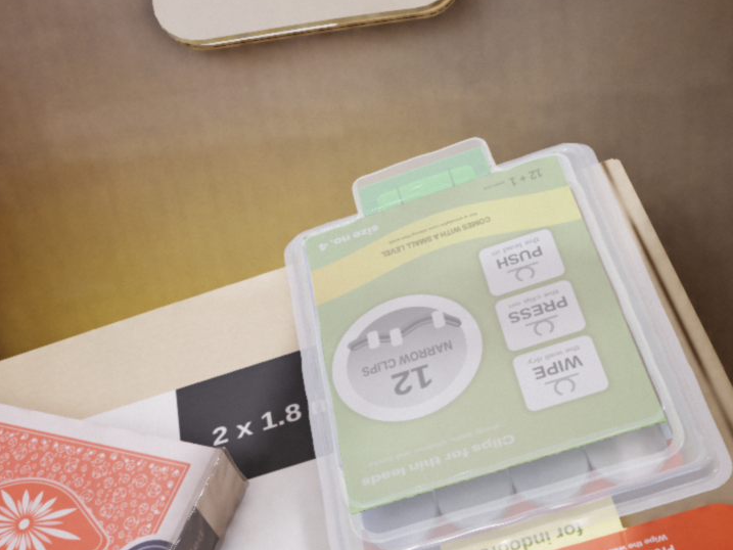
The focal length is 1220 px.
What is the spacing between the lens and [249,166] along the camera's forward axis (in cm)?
44.4

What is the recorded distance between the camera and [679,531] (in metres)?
0.28

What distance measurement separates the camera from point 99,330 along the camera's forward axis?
1.244 feet

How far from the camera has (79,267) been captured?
18.18 inches

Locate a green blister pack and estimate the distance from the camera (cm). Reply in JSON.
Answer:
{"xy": [522, 378], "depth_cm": 29.7}

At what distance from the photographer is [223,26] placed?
40.0cm

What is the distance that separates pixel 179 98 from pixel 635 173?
6.47 inches

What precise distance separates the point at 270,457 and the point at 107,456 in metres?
0.04

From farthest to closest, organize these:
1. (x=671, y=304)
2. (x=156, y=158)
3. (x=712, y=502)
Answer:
(x=156, y=158), (x=671, y=304), (x=712, y=502)

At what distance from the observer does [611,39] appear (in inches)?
16.49

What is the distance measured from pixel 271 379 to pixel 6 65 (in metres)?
0.16

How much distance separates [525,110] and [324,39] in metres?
0.07

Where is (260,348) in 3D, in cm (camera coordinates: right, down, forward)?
(-3.1, 2.1, 35.6)

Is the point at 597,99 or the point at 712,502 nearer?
the point at 712,502

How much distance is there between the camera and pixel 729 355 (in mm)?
472

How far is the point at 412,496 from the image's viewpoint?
285 mm

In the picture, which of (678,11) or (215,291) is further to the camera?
(678,11)

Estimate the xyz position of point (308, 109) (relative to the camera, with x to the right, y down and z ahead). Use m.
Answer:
(-0.021, -0.059, 0.434)
